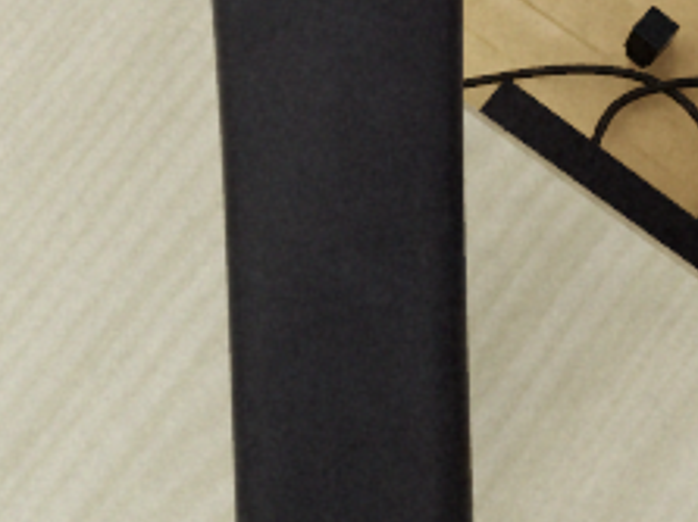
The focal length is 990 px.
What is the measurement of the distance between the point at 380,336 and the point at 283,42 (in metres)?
0.031

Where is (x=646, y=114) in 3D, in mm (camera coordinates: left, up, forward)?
(-283, 138, 960)

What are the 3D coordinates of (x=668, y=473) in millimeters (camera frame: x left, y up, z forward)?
(-60, -40, 182)

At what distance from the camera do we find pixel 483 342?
0.623ft

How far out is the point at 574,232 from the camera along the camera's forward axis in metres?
0.195

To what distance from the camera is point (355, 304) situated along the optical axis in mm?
96

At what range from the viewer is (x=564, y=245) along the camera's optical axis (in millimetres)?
194

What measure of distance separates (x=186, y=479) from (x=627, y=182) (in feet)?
2.355

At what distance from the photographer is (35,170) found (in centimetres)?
20.2

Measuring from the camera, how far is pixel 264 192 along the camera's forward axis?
9.9 centimetres

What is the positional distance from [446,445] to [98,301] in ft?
0.379

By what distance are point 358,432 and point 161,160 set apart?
11.9 cm

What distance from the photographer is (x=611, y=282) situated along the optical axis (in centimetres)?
19.2

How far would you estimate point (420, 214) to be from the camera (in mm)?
98

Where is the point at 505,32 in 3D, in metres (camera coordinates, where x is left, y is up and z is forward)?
(-0.152, 0.220, 0.987)

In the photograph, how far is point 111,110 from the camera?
0.205m
